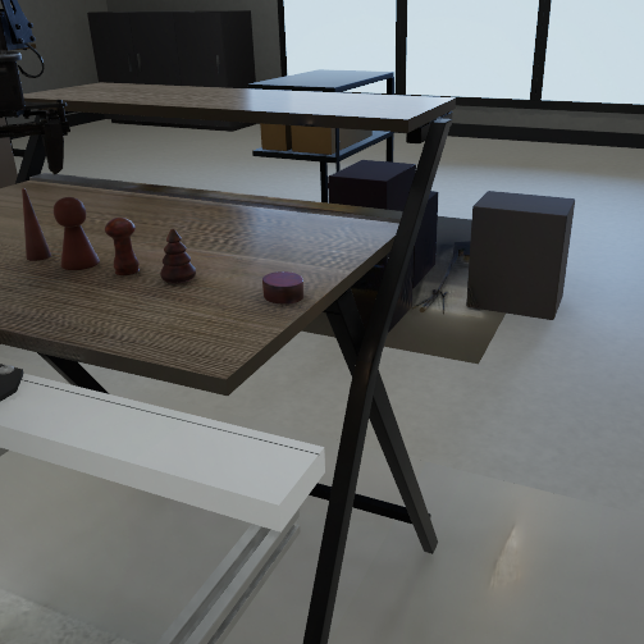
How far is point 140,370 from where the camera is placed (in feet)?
1.765

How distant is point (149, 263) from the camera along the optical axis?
73.1 cm

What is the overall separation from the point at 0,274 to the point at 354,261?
0.364 meters

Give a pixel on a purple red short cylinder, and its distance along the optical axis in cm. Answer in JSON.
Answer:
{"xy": [283, 291], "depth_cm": 61.6}

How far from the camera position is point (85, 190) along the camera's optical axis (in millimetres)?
1023

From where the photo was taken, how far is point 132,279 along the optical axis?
2.259ft

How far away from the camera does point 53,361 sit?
3.823 ft

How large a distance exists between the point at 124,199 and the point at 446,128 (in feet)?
1.507

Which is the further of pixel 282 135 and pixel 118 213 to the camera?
pixel 282 135

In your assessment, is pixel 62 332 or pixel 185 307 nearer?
pixel 62 332

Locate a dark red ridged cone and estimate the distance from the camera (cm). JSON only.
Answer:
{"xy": [170, 273], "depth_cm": 66.9}

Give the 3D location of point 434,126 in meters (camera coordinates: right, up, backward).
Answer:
(0.141, 0.245, -0.836)

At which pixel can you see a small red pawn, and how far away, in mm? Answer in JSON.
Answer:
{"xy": [119, 236], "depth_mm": 679}

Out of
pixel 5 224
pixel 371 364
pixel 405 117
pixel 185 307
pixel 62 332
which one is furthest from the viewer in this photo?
pixel 5 224

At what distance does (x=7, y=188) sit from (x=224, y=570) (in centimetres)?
85.8

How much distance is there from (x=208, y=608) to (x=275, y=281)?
12.96 inches

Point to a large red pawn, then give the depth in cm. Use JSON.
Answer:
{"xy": [69, 217], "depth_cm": 69.6}

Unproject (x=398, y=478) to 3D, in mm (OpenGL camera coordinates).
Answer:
(116, -237, -1019)

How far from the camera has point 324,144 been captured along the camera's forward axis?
7.427 feet

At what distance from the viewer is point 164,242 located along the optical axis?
0.792m

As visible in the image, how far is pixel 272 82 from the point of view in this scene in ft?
7.556
